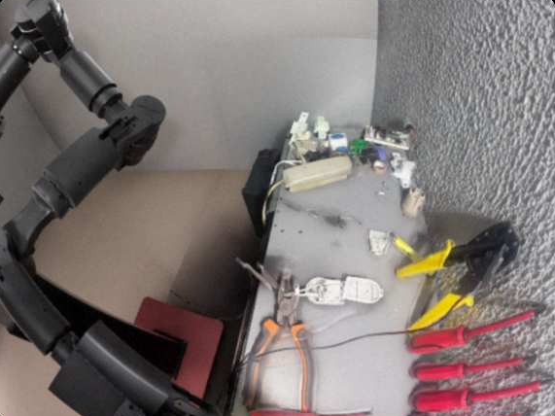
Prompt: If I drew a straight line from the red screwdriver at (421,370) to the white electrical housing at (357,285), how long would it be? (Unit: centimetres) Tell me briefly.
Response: Just about 16.3 cm.

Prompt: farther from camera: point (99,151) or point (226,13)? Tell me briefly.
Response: Point (226,13) is the farther one.

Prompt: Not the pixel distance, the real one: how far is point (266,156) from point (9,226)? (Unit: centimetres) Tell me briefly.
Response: Roughly 102.3 cm.

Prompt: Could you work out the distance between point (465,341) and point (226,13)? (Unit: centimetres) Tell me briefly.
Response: 126.8 cm

